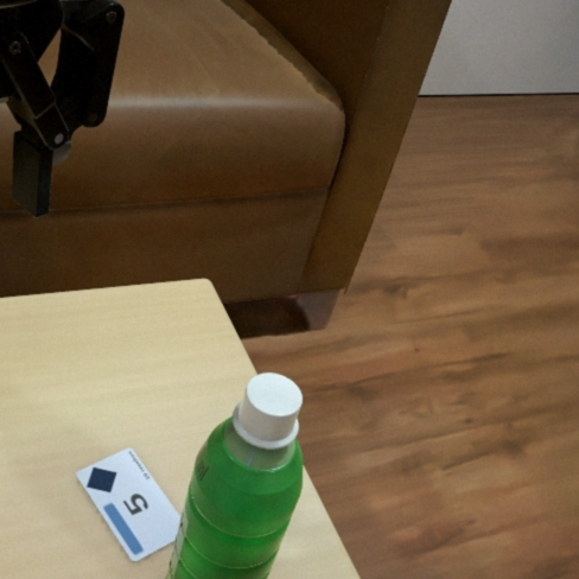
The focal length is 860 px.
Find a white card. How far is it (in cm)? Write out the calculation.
Pixel: (138, 532)
Edges: (104, 520), (158, 485)
Span in the image = sqrt((158 - 104)**2 + (520 - 485)**2) = 64 px
True span ~ 4.9 cm
Distance = focal length * true span / span in the image = 860 * 4.9 / 64 = 65.8 cm
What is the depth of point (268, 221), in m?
1.271
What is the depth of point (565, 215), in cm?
197.4
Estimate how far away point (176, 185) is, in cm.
114.3
